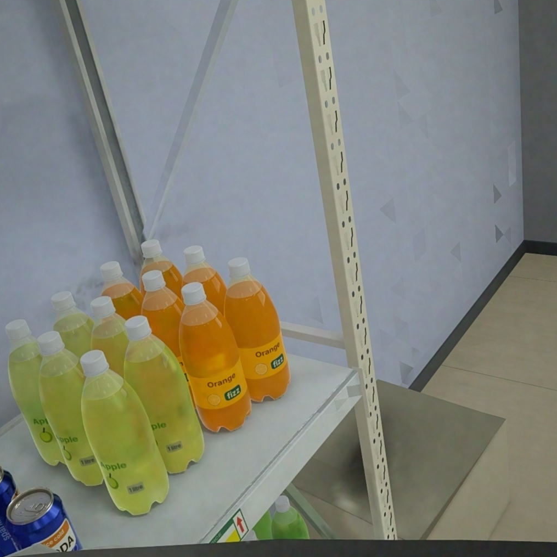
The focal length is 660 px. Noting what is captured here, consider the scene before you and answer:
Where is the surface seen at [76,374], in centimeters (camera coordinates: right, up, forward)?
(-27.1, -12.9, 88.0)

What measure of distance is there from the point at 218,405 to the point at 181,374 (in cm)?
9.7

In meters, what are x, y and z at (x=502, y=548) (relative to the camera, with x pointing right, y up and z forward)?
(0.006, -0.007, 0.018)

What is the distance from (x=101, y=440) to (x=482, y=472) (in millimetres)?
1277

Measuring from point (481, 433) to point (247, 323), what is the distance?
1111 mm

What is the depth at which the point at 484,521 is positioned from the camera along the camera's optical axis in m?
1.851

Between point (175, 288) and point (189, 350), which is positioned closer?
point (189, 350)

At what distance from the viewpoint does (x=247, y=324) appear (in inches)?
38.45

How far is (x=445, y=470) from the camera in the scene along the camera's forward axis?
173.2cm

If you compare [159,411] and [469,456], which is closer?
[159,411]

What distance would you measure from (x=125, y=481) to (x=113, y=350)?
18.9cm

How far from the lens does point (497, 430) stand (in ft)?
6.013

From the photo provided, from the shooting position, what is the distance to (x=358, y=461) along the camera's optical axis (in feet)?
5.974

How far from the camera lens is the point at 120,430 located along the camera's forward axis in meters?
0.811

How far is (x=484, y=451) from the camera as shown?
5.807ft

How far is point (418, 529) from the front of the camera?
5.182 ft

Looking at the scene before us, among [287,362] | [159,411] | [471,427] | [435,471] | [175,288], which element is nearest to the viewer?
[159,411]
